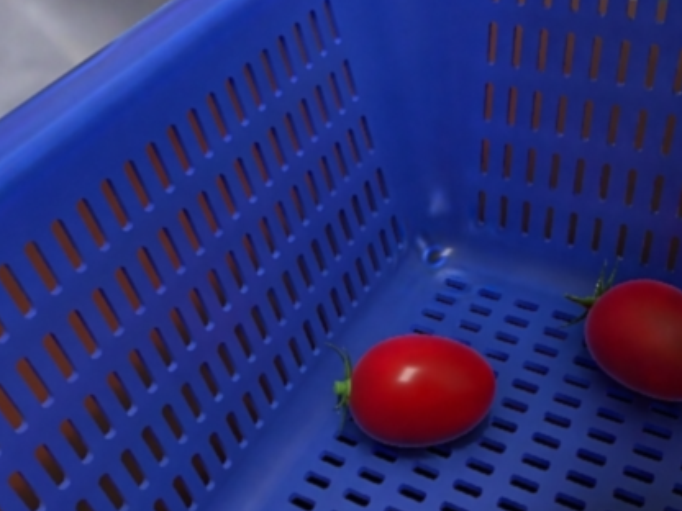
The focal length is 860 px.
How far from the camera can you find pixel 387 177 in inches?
10.20

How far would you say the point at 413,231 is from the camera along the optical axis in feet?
0.900

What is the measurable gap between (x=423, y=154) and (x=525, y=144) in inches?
1.26

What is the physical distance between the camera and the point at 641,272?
250 mm

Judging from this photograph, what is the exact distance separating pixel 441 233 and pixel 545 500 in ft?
0.329

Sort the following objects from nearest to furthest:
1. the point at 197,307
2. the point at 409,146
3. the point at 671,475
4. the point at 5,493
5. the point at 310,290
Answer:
the point at 5,493, the point at 671,475, the point at 310,290, the point at 409,146, the point at 197,307

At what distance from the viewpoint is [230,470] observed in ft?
0.706

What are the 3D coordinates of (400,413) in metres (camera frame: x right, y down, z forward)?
(0.015, 0.039, 0.207)

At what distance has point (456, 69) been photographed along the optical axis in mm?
252

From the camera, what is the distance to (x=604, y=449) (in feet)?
0.708

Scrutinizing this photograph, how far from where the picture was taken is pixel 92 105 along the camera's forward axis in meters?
0.172

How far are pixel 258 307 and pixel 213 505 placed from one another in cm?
5.1

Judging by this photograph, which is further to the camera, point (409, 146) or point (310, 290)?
point (409, 146)

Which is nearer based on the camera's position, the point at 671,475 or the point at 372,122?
the point at 671,475

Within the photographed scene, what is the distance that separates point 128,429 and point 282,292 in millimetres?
57

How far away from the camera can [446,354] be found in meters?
0.211

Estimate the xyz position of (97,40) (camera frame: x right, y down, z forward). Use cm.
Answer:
(-11.2, -9.9, 40.0)

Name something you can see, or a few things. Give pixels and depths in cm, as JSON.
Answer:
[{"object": "red grape tomato", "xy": [425, 375], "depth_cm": 20.7}]
